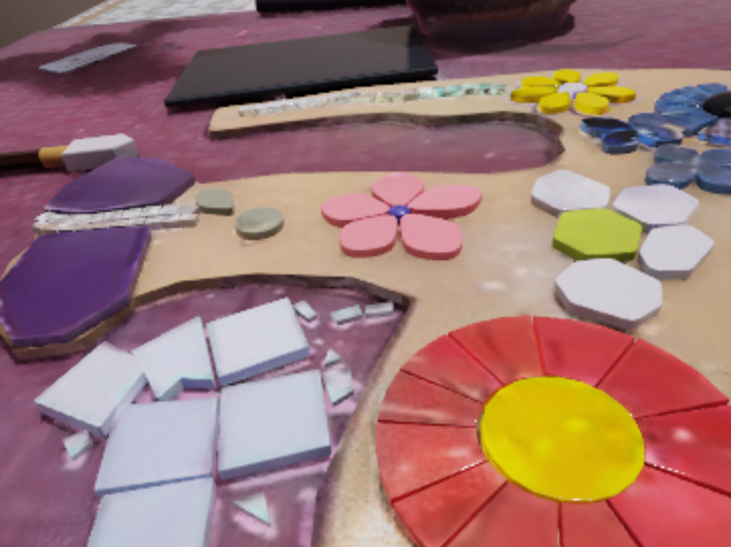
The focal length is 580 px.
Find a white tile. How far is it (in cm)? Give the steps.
Pixel: (136, 457)
Edges: (105, 451), (217, 443)
Apparent size = sqrt((217 - 105)**2 + (451 - 443)**2) = 112 px
True size ~ 2.1 cm
Distance from the camera = focal length * true size / apparent size = 580 * 2.1 / 112 = 10.9 cm
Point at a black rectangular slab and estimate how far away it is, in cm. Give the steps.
Pixel: (372, 61)
Edges: (177, 79), (427, 49)
Apparent size = sqrt((427 - 177)**2 + (79 - 49)**2) = 252 px
True size ~ 12.1 cm
Distance from the camera = focal length * true size / apparent size = 580 * 12.1 / 252 = 27.8 cm
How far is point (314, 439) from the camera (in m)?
0.103
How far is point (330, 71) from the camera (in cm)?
26.3
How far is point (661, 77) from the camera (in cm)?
21.9
